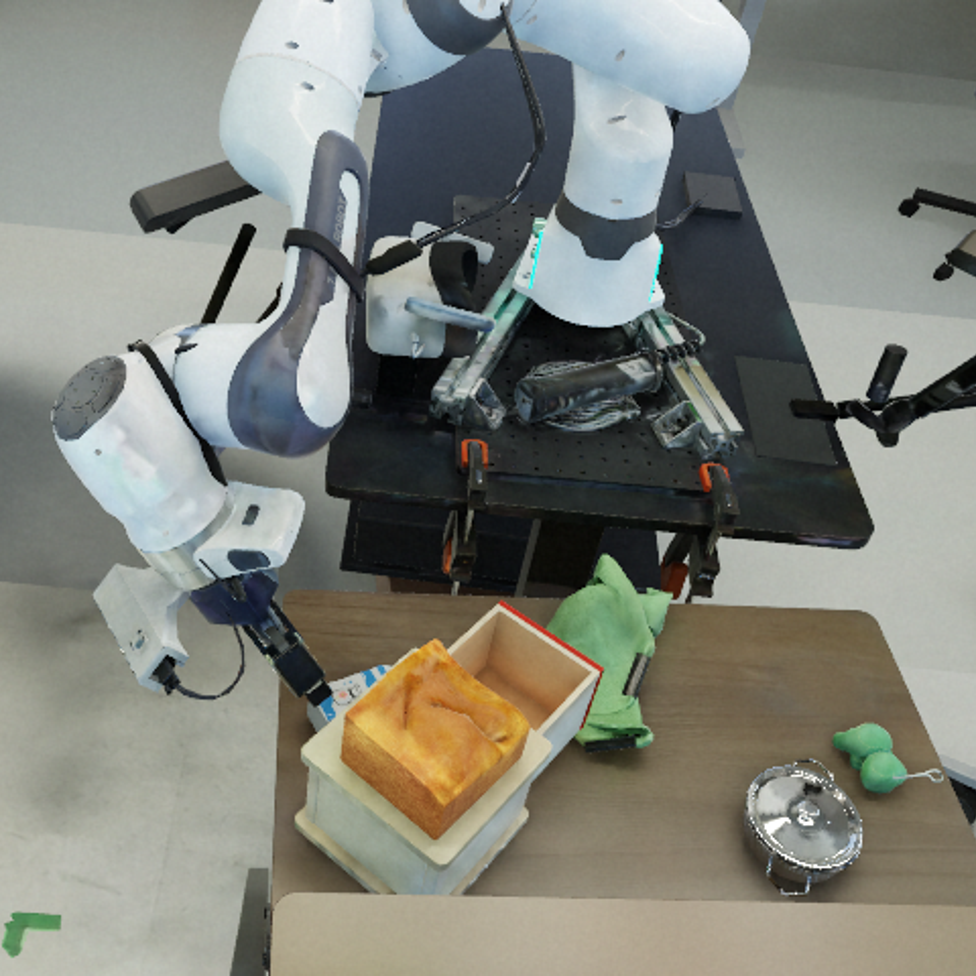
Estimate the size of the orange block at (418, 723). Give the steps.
True span ~ 11.6 cm
Endpoints: (378, 683), (485, 790)
Span in the image = sqrt((485 - 378)**2 + (790 - 683)**2) = 151 px
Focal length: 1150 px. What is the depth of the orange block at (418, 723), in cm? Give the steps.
Depth = focal length * true span / span in the image = 1150 * 11.6 / 151 = 88.3 cm
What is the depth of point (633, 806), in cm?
103.0
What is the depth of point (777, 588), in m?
2.254
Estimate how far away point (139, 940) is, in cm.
162.8
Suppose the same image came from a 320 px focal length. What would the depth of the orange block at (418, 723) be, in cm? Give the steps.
Depth = focal length * true span / span in the image = 320 * 11.6 / 151 = 24.6 cm
